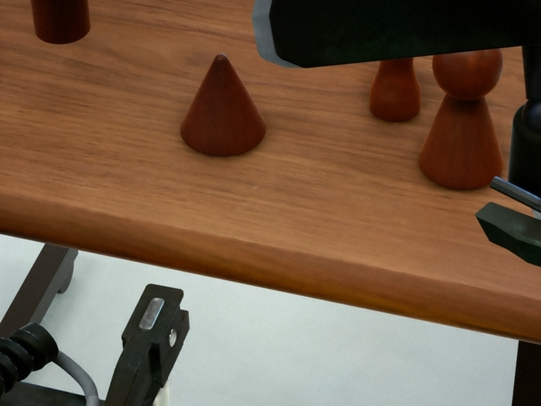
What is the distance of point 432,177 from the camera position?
3.132 ft

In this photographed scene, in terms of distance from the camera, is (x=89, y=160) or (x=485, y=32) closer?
(x=485, y=32)

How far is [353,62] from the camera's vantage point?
0.61 m

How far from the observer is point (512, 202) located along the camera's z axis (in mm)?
946

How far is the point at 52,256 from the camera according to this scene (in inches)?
76.69

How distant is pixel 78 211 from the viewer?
3.101 ft

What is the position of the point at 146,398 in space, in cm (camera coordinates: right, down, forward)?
(-5.0, 7.9, 85.0)

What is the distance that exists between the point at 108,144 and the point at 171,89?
4.9cm

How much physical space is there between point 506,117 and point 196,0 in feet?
0.57

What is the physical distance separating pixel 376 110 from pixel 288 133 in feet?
0.14

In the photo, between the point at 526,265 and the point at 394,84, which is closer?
the point at 526,265

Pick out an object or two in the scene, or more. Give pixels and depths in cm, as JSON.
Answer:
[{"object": "dark red large pawn", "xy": [451, 137], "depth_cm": 94.2}, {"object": "dark red short cone", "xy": [224, 127], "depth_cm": 96.5}, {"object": "dark red short pawn", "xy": [384, 97], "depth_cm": 98.1}]

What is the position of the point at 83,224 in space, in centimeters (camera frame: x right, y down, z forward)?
(-8.3, 1.0, 94.4)

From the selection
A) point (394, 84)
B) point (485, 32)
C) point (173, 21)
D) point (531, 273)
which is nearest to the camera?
point (485, 32)

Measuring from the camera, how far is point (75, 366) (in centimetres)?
86.1

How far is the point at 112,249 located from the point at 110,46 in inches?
5.25

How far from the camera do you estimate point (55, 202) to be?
94.8cm

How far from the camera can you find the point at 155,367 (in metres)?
0.85
